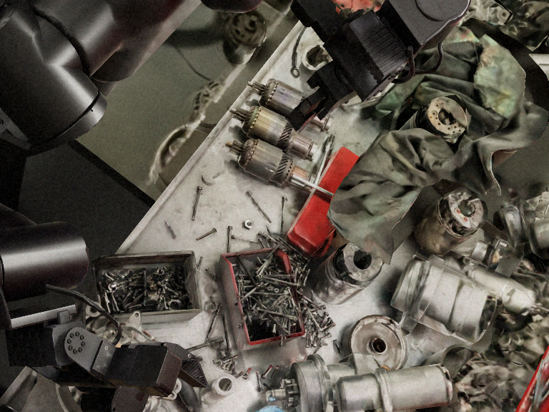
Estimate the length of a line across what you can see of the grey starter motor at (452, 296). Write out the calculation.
Physical span ≈ 20.7 cm
Edges: (399, 310), (516, 281)
Span in pixels = √((516 - 399)² + (310 - 281)²) = 121 px
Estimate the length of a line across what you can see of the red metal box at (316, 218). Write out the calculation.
Physical span ≈ 10.3 cm
Edges: (299, 248), (330, 196)
Span in pixels = √((330 - 299)² + (248 - 196)²) = 61 px
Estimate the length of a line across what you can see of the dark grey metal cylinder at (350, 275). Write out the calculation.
Physical span ≈ 7.4 cm
Edges: (332, 253), (361, 290)
Span in pixels = √((361 - 332)² + (290 - 253)²) = 47 px
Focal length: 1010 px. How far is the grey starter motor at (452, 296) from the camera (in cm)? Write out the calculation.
Depth = focal length × physical span / span in pixels = 1010 × 20.7 / 121 = 172.8 cm
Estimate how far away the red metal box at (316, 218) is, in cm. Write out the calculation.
Depth = focal length × physical span / span in pixels = 1010 × 10.3 / 61 = 170.5 cm
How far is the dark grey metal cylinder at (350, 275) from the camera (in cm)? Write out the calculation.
Depth = focal length × physical span / span in pixels = 1010 × 7.4 / 47 = 159.0 cm
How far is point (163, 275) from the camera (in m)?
1.583
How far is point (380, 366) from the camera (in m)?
1.561
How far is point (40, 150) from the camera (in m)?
1.015
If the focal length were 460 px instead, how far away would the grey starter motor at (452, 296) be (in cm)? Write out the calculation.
Depth = focal length × physical span / span in pixels = 460 × 20.7 / 121 = 78.7 cm
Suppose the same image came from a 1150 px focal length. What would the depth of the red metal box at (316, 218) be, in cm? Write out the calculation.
Depth = focal length × physical span / span in pixels = 1150 × 10.3 / 61 = 194.2 cm
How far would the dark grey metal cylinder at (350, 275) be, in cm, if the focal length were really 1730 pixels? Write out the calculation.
Depth = focal length × physical span / span in pixels = 1730 × 7.4 / 47 = 272.4 cm
